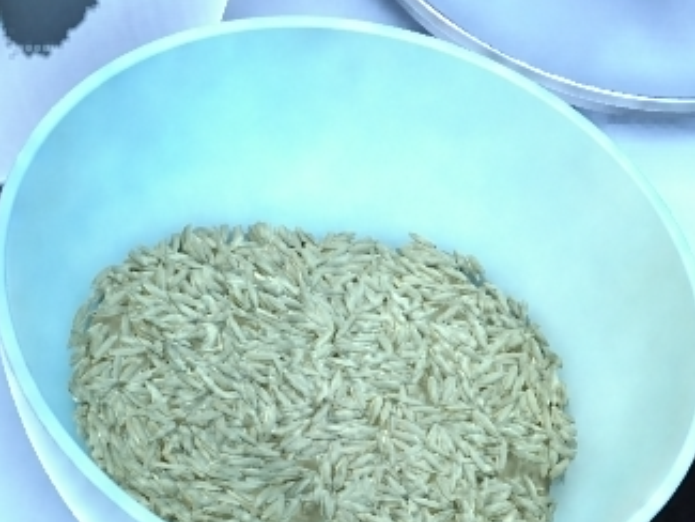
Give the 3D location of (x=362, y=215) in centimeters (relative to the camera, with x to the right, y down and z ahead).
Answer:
(0.4, -1.1, 49.3)

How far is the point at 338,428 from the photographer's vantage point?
1.495ft

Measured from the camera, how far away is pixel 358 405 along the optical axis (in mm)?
460

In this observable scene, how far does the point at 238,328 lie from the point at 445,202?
6.0 centimetres

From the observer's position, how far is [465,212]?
0.487 m

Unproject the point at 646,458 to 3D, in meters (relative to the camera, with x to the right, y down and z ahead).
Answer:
(0.064, 0.042, 0.434)

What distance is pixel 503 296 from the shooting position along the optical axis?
1.591 ft

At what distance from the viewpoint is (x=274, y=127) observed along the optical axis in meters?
0.479

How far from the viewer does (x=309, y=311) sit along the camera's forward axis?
1.552 ft

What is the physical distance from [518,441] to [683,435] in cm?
5.6

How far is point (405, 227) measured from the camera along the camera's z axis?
49.3 cm

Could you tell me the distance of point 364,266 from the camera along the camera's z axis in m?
0.490
